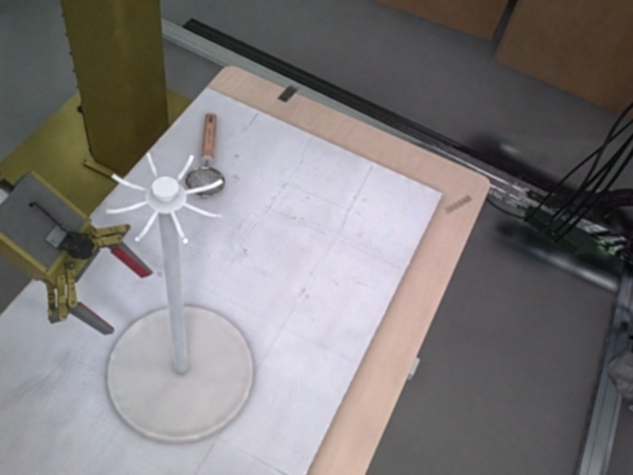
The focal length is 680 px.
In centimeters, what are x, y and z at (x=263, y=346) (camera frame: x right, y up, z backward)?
(-8.1, -16.6, -103.4)

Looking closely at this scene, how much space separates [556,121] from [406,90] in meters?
0.53

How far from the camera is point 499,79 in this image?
2.44 m

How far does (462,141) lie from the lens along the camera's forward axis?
2.23 metres

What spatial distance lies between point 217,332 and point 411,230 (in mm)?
394

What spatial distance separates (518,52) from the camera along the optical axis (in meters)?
2.43

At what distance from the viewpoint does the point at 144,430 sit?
925 millimetres

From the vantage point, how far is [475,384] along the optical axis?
173.7 centimetres

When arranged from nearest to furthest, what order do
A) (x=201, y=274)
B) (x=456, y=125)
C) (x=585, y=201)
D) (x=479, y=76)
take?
(x=201, y=274) < (x=585, y=201) < (x=456, y=125) < (x=479, y=76)

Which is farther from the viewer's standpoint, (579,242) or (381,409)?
(579,242)

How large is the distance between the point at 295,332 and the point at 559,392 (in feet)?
3.26

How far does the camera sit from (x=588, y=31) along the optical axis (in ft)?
7.40

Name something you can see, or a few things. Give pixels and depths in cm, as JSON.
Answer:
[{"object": "small mesh strainer", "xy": [208, 145], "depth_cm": 122.7}, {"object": "white stand", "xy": [197, 382], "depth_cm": 97.8}]

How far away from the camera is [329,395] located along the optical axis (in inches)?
39.47

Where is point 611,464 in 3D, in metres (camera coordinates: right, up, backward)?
(0.719, -0.554, -1.659)

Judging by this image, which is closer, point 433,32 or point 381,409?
point 381,409

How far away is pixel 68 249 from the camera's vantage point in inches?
30.96

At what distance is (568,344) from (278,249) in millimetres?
1057
